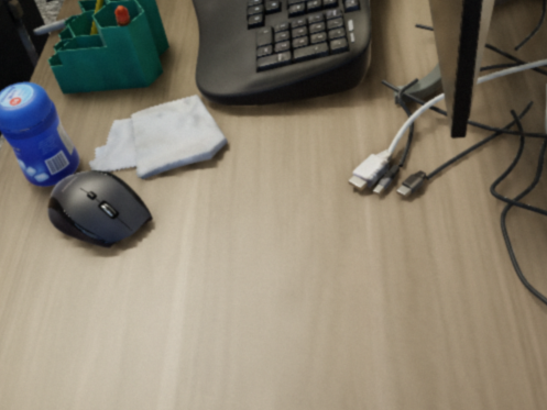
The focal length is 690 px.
The black mouse seen at 98,211 lies at a distance from the gray cloth seen at 150,132 of about 13.2 cm.
Looking through the camera, the green pen holder seen at 141,41 is about 77.3 cm away.
The picture puts the black mouse seen at 98,211 at a depth of 64.1 cm.
